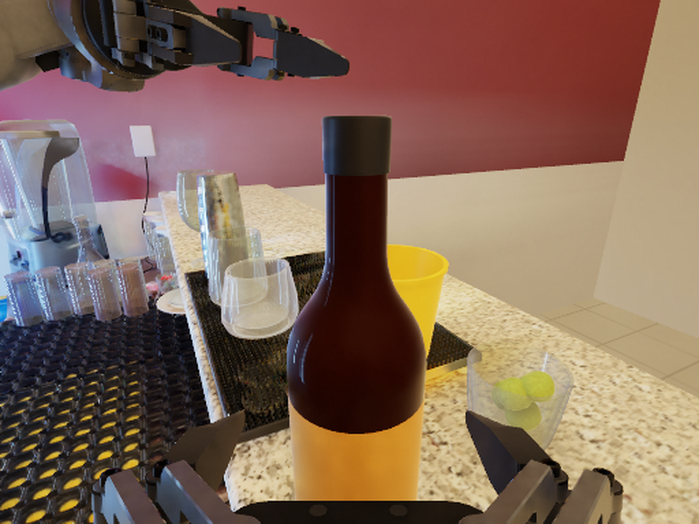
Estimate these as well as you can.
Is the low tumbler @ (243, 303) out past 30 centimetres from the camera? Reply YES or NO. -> YES
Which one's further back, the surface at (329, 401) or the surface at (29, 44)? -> the surface at (29, 44)
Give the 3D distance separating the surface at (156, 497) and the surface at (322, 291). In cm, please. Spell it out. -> ten centimetres
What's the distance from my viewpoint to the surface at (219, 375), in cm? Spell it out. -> forty-four centimetres
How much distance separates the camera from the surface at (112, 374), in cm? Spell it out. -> eighty-eight centimetres
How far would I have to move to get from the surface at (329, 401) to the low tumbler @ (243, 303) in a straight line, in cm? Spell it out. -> thirty-two centimetres
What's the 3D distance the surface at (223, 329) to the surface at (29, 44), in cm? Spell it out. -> thirty-five centimetres
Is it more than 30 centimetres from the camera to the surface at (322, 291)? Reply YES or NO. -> NO
